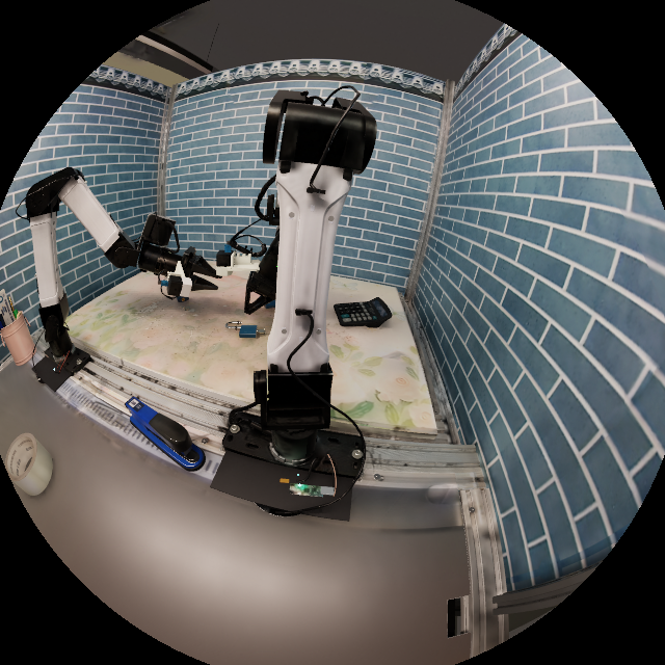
**From the camera, how far is the black calculator at (x=349, y=313)? Tell me briefly.**
The depth of the black calculator at (x=349, y=313) is 26.5 inches.

**ok so pixel (x=274, y=287) and the blue stapler at (x=179, y=443), which one is further away from the camera in this shot
Use a full sentence.**
Comparing the blue stapler at (x=179, y=443) and pixel (x=274, y=287), the more distant object is pixel (x=274, y=287).

**Find the depth of pixel (x=238, y=201). Tell me briefly.**
The photo places pixel (x=238, y=201) at a depth of 34.1 inches.

**Let me know how far beyond pixel (x=478, y=142) pixel (x=182, y=189) sits along the viewing direction. Use a full sentence.**
The distance from the camera to pixel (x=182, y=189) exceeds that to pixel (x=478, y=142) by 17.3 inches.

**Report the depth value at pixel (x=196, y=97). Tell me briefly.**
Pixel (x=196, y=97) sits 23.6 inches from the camera.

